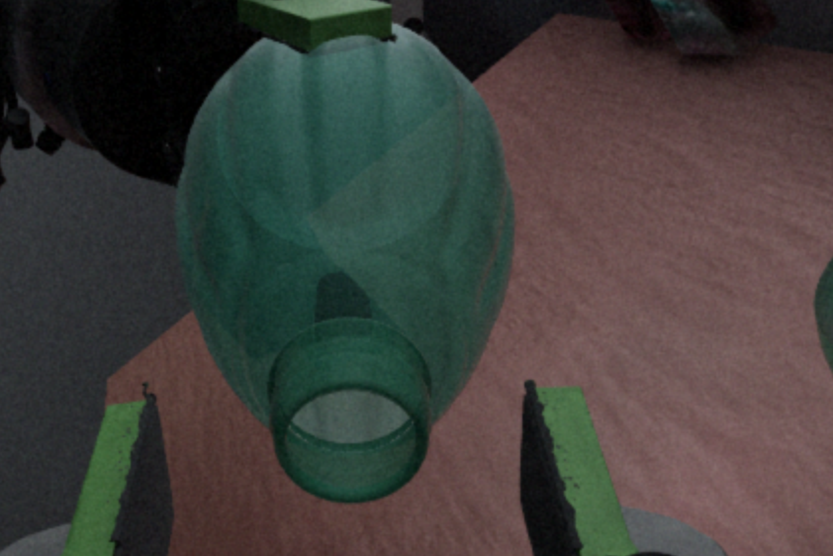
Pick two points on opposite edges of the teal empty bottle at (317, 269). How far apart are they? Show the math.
Real size ≈ 6.9 cm
Opposite edges: (184, 284), (514, 248)
Size in pixels = sqrt((514 - 184)^2 + (284 - 248)^2) = 332 px
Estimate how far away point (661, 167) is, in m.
0.660
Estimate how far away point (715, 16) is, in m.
0.693
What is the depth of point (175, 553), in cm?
69.3
